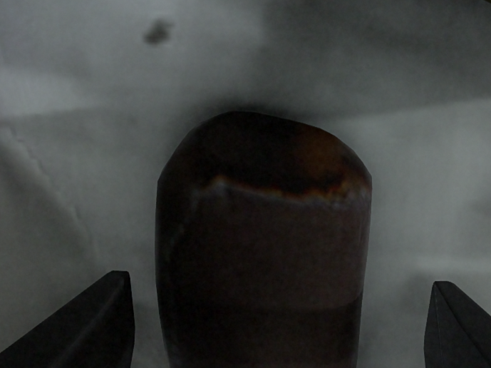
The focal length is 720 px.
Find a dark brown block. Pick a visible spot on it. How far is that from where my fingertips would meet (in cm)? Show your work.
Where the fingertips would meet: pixel (280, 305), depth ≈ 11.7 cm
Dark brown block: pixel (246, 185), depth ≈ 9.4 cm
Ahead = object depth − fingertip depth = 9.4 − 11.7 = -2.3 cm
Right of the fingertips ≈ -0.4 cm
Down from the fingertips ≈ -2.1 cm
Distance = √(ahead² + right² + down²) = √((-2.3)² + (-0.4)² + (-2.1)²) = 3.1 cm
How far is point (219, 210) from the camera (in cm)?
9.5
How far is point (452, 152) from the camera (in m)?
0.112
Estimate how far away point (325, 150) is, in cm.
10.1
